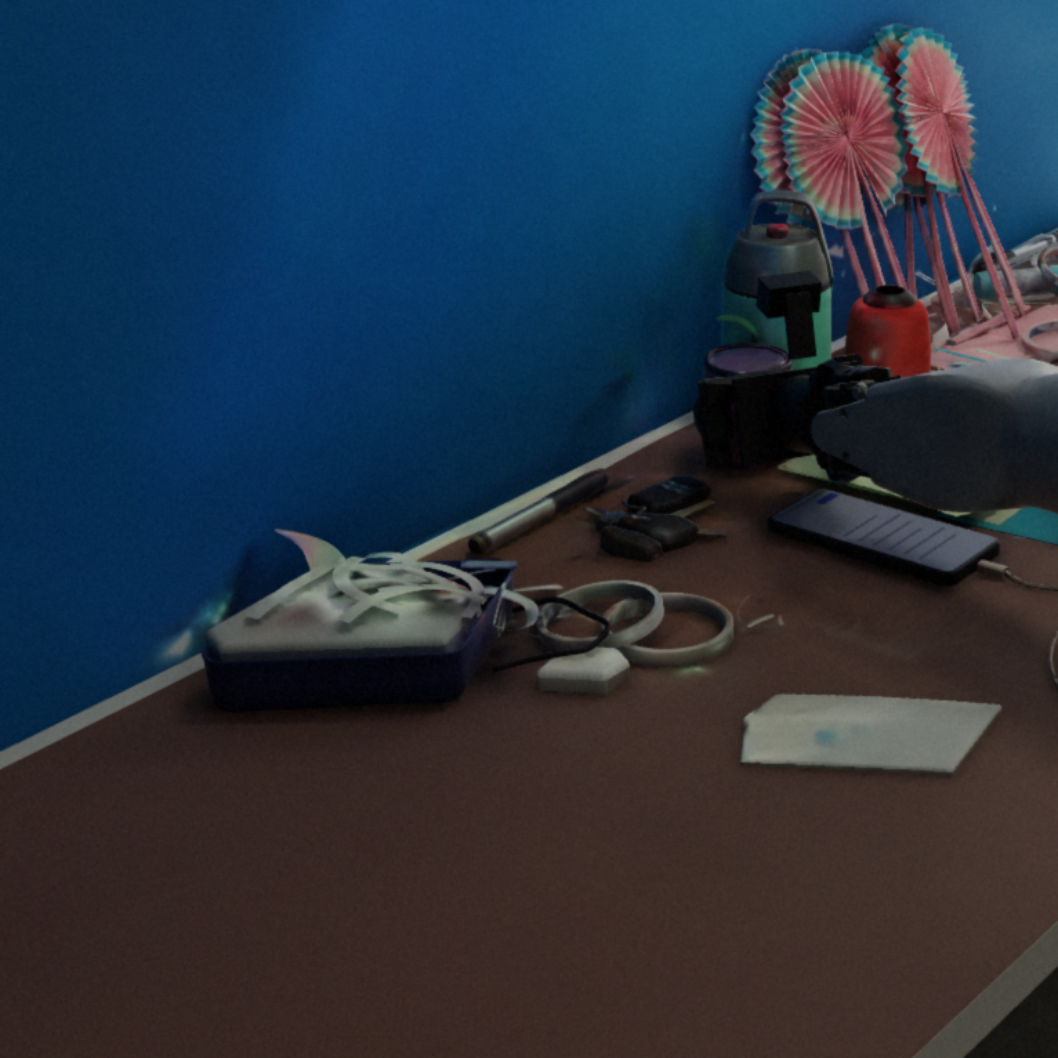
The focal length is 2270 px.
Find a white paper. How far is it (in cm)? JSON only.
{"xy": [942, 725], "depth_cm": 141.1}
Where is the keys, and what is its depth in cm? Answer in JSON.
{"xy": [612, 531], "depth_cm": 164.5}
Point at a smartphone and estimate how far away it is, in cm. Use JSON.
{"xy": [877, 540], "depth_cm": 164.5}
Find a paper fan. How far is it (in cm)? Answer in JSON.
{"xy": [866, 108], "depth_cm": 193.1}
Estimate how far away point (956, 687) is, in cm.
146.6
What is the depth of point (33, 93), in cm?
128.9
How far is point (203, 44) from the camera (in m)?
1.380
